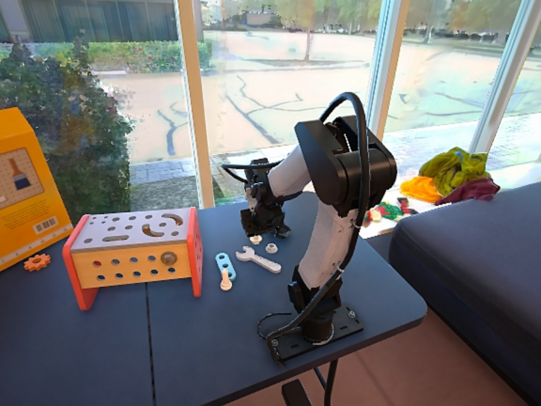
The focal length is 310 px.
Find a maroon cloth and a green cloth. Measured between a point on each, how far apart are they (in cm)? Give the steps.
Maroon cloth: at (485, 192), depth ≈ 166.6 cm
Green cloth: at (466, 169), depth ≈ 173.5 cm
Difference across the image ≈ 14.1 cm
Depth difference = 173.5 − 166.6 = 6.9 cm
Straight-line distance = √(difference across the image² + depth difference²) = √(14.1² + 6.9²) = 15.7 cm
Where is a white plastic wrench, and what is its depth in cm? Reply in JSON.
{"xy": [270, 266], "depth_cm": 78.4}
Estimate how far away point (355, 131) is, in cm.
41.9
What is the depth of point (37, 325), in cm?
63.0
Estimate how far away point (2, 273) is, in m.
0.754
